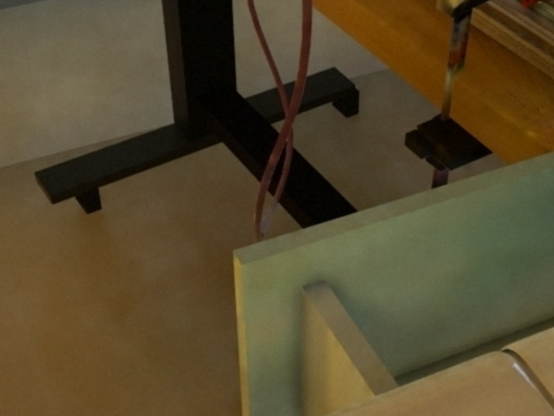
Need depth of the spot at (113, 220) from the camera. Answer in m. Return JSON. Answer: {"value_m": 1.80}
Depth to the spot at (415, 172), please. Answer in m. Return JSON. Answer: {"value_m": 1.89}
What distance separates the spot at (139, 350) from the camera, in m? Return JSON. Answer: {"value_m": 1.56}
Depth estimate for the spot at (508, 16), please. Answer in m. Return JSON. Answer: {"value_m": 0.66}
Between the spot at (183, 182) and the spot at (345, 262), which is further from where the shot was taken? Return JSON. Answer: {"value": "spot at (183, 182)"}
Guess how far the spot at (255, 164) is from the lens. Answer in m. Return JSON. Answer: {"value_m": 1.67}
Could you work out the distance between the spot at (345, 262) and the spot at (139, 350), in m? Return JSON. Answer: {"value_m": 1.12}
